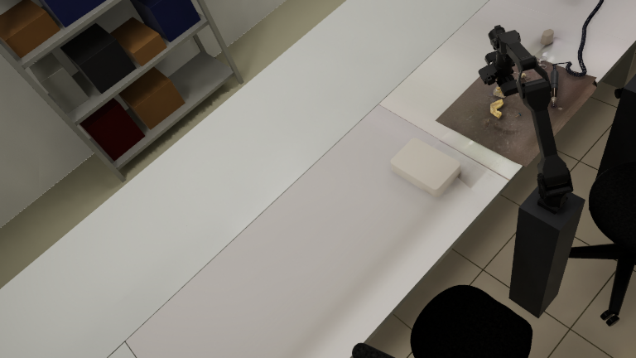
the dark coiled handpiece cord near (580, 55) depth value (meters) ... 1.93
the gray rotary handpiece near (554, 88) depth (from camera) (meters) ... 1.86
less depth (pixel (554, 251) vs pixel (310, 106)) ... pixel (554, 251)
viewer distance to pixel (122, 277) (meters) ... 1.88
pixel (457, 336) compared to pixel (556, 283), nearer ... pixel (457, 336)
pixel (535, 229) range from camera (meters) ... 1.67
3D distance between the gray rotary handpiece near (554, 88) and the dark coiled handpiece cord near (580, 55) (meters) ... 0.20
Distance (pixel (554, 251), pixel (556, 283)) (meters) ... 0.40
